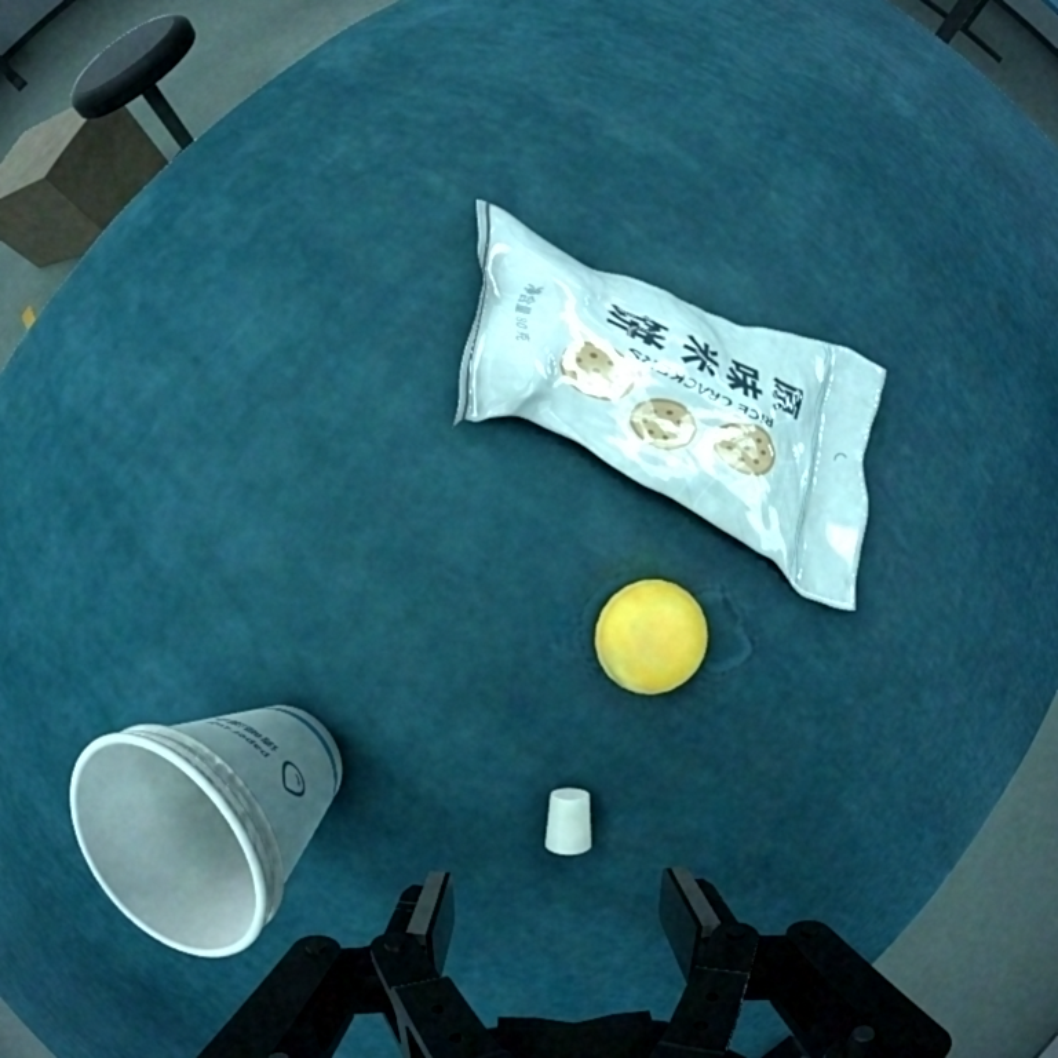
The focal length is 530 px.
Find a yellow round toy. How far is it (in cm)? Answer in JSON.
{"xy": [652, 620], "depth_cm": 19.3}
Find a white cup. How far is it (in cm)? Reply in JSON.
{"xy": [269, 783], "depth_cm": 13.4}
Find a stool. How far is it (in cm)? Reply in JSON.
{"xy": [142, 83], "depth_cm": 52.5}
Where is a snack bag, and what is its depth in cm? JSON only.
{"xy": [780, 436], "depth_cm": 19.6}
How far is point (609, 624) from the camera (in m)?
0.201
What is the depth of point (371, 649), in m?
0.211
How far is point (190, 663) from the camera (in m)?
0.209
